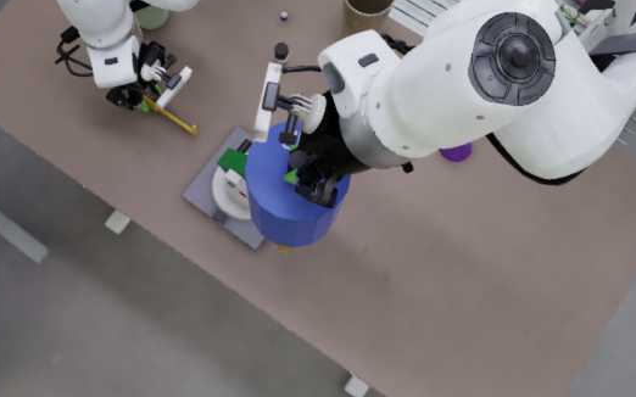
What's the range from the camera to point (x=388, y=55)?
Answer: 23.5 inches
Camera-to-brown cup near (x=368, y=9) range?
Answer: 46.5 inches
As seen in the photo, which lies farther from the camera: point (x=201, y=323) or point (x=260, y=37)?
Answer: point (x=201, y=323)
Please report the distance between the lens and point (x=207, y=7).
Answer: 48.3 inches
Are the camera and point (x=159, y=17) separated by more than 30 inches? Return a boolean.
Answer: true
